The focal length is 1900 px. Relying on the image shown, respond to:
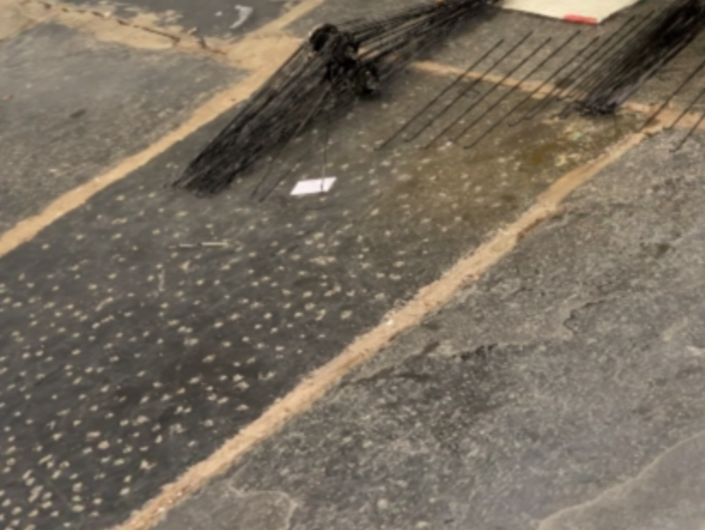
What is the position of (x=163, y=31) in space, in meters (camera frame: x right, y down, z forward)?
(-0.261, -0.321, 2.616)

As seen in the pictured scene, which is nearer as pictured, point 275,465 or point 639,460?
point 639,460

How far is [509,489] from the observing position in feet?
5.07

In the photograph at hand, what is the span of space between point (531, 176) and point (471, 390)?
14.46 inches

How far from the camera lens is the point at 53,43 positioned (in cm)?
269.4

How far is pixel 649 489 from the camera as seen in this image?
1.50 metres

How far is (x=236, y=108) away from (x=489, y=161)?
1.390ft

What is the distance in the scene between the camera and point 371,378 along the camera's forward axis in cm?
174.1

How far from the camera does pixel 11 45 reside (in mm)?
2736

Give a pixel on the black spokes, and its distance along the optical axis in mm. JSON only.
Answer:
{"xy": [352, 81], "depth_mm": 2237}

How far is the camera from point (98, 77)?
2539 millimetres

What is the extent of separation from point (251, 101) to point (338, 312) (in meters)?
0.46

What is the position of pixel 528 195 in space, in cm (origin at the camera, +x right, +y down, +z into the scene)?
(18.0, -7.1, 194.4)

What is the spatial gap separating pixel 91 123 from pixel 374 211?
55.3cm

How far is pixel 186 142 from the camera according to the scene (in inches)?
89.98

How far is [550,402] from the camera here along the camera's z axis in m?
1.63
